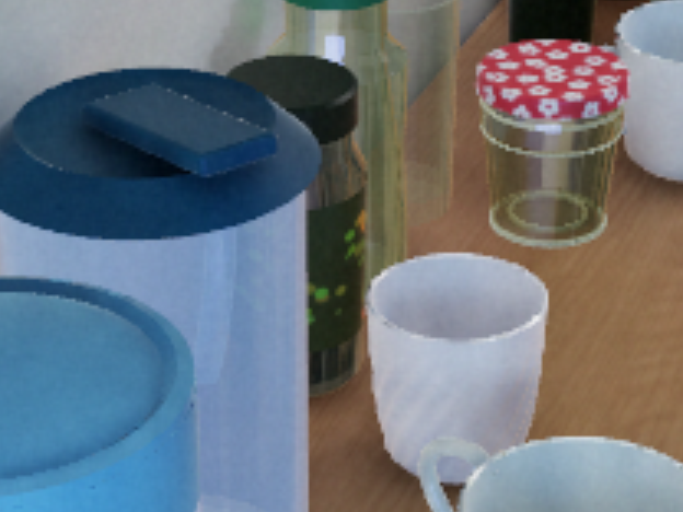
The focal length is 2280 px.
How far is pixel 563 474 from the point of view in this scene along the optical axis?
92.0cm

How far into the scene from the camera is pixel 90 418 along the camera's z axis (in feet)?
2.081

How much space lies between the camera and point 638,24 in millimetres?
1318

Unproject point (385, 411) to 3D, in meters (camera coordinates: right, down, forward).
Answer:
(0.020, 0.070, 1.022)

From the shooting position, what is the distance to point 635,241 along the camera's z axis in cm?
123.2

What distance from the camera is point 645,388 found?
1.099 m

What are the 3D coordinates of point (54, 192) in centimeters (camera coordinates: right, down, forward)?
(-10.4, -2.3, 82.9)

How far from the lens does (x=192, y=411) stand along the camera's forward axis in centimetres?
65.5

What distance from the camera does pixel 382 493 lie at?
40.26 inches

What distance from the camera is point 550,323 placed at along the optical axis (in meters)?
1.155

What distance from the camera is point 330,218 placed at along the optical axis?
1046 mm

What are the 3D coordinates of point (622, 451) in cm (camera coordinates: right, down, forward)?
(11.3, 7.9, 91.2)
